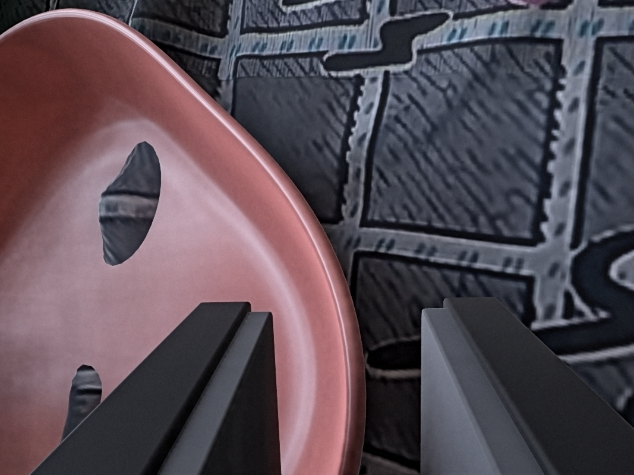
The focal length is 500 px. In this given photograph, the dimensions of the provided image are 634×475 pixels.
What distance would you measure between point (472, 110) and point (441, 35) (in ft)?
0.059

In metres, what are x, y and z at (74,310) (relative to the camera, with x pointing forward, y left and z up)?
(0.133, 0.064, -0.019)

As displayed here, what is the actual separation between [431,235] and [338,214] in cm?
2.1

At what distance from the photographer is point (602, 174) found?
0.084m

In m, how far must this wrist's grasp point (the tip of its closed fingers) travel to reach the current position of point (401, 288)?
0.035

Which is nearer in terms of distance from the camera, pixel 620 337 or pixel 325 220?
pixel 620 337

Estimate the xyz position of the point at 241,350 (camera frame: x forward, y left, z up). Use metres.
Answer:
(0.051, 0.008, -0.012)

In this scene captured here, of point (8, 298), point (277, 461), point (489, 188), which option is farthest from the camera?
point (8, 298)

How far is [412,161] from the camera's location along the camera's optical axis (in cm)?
10.0

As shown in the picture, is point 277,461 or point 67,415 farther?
point 67,415

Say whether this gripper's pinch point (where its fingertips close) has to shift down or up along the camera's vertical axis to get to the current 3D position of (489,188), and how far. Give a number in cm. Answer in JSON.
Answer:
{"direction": "up", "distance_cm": 3.1}

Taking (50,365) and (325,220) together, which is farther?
(50,365)

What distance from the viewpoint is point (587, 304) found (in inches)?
3.24

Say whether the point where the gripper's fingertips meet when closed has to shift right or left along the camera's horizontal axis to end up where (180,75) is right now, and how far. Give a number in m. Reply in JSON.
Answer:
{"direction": "left", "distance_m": 0.030}

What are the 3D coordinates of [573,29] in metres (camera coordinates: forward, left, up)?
(0.089, -0.047, 0.038)

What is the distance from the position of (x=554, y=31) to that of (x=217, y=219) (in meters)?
0.079

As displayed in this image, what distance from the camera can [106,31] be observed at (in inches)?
4.28

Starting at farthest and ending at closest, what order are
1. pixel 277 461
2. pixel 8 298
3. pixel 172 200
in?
pixel 8 298
pixel 172 200
pixel 277 461

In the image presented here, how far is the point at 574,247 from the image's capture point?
0.275 feet

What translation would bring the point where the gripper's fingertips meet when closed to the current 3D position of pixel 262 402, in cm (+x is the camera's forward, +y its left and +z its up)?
(-1.1, 1.0, 0.4)

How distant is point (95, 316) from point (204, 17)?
81mm

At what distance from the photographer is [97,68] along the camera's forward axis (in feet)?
0.411

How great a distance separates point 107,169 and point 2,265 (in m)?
0.047

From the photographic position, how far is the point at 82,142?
0.141 m

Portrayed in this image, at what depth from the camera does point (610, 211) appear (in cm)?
8.2

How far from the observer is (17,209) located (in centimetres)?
14.8

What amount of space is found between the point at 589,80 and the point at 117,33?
93 mm
